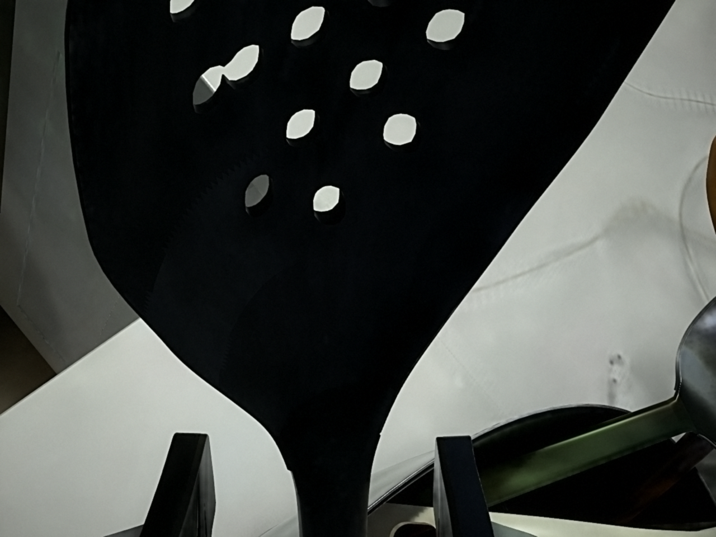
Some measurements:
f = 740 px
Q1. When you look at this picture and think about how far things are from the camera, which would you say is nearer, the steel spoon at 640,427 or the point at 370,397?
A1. point at 370,397

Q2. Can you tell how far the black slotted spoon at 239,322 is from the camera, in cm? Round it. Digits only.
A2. 11

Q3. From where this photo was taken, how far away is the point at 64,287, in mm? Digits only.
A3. 843

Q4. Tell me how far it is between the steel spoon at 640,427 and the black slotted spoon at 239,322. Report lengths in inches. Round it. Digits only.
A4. 7

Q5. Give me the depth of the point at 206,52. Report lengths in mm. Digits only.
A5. 85

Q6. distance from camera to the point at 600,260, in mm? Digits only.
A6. 502

